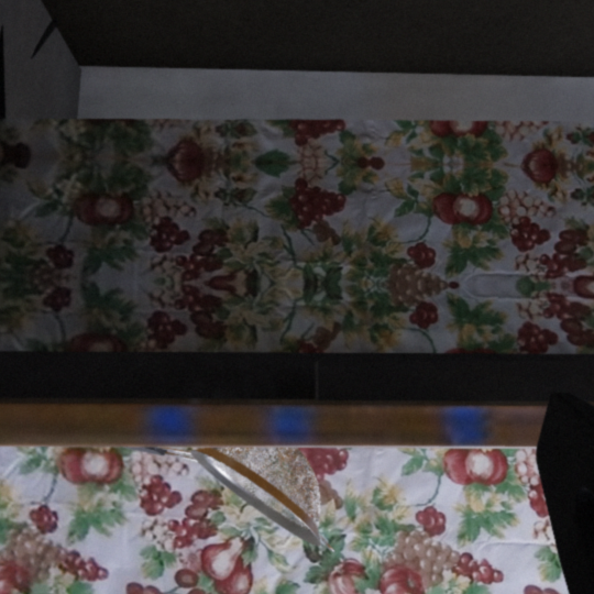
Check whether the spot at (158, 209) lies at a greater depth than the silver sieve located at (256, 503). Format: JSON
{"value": true}
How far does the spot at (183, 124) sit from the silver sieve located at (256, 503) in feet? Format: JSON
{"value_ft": 2.4}
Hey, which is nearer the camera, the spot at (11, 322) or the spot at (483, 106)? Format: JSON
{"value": "spot at (11, 322)"}
